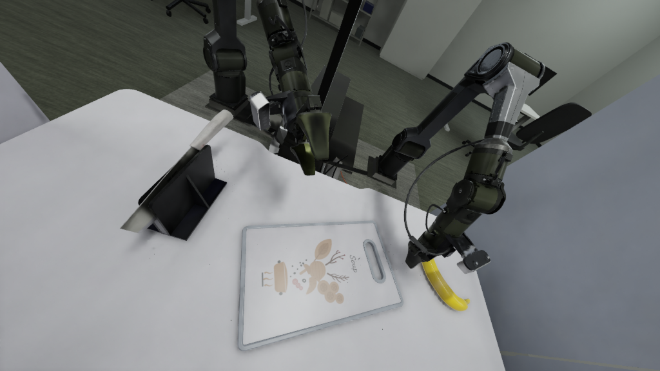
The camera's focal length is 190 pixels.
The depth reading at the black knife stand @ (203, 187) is 0.436 m.
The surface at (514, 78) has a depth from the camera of 0.335 m.
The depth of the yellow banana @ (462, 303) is 0.498 m.
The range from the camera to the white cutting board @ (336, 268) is 0.454 m.
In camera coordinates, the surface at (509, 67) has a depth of 0.333 m.
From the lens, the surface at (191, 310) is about 0.332 m away.
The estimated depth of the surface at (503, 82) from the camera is 0.344 m.
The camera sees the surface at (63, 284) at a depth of 0.297 m.
